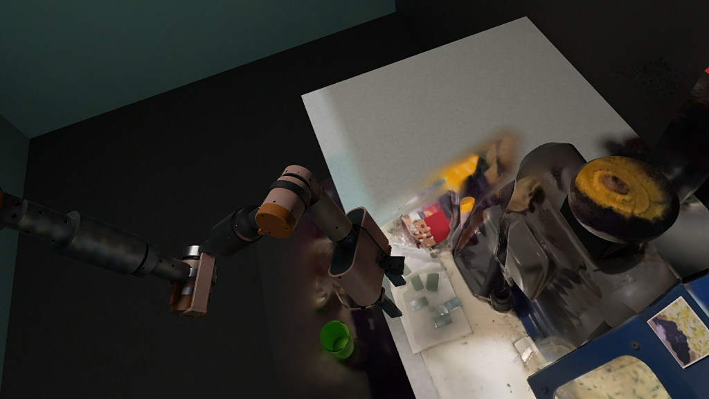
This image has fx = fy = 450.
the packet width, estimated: 10.2 cm
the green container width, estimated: 8.7 cm
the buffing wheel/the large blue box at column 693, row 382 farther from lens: the buffing wheel
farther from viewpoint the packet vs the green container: the green container
